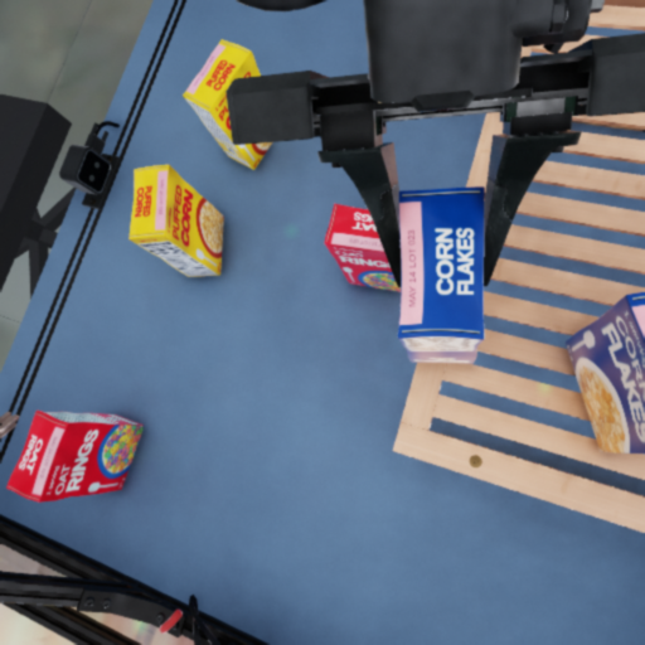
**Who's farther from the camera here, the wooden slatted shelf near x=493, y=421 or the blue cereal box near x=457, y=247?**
The wooden slatted shelf

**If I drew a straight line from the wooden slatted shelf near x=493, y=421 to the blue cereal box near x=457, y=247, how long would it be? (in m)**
Around 0.162 meters

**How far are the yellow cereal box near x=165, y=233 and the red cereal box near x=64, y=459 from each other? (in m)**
Around 0.233 meters

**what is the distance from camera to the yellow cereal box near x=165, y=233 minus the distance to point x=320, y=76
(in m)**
Around 0.255 meters

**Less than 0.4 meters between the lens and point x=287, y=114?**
Yes

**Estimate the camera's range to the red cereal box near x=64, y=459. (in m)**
Around 0.487 meters

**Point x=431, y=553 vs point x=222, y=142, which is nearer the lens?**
Point x=431, y=553

